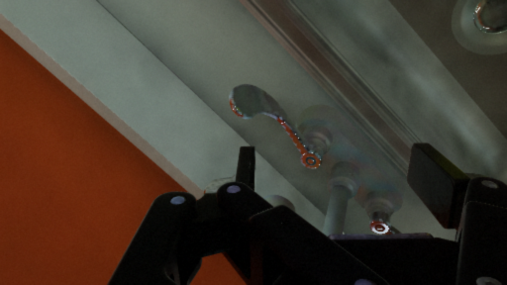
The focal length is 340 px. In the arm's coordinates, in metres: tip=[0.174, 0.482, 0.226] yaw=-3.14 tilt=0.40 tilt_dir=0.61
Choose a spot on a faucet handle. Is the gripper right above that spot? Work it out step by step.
Faucet handle: pixel (245, 101)
Where the gripper would land: (368, 9)
Offset right in the image ≈ -0.078 m
Offset up in the image ≈ -0.026 m
Image right, in the arm's axes = (cos(yaw), sin(yaw)) = (cos(-3.14), sin(-3.14)) = (-1.000, -0.002)
Image up, in the arm's axes = (-sin(yaw), cos(yaw)) = (0.002, -1.000)
Move = offset right · image right + offset up · image up = -0.078 · (-1.000, -0.002) + (-0.026) · (0.002, -1.000) = (0.078, 0.026) m
Target = tip + move = (0.174, 0.482) + (0.078, 0.026) = (0.252, 0.508) m
Length of the move = √(0.078² + 0.026²) = 0.082 m
Lined up (within 0.02 m)? 0.082 ≥ 0.02, so no
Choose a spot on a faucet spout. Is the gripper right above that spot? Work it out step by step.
Faucet spout: pixel (338, 211)
Where the gripper would land: (368, 9)
Offset right in the image ≈ 0.008 m (as if seen from straight overhead; perspective puts the point's pixel left of the landing spot)
Offset up in the image ≈ -0.128 m
Image right, in the arm's axes = (cos(yaw), sin(yaw)) = (cos(-3.14), sin(-3.14)) = (-1.000, -0.002)
Image up, in the arm's axes = (-sin(yaw), cos(yaw)) = (0.002, -1.000)
Move = offset right · image right + offset up · image up = 0.008 · (-1.000, -0.002) + (-0.128) · (0.002, -1.000) = (-0.008, 0.128) m
Target = tip + move = (0.174, 0.482) + (-0.008, 0.128) = (0.166, 0.610) m
Length of the move = √((-0.008)² + 0.128²) = 0.128 m
Lined up (within 0.02 m)? 0.128 ≥ 0.02, so no
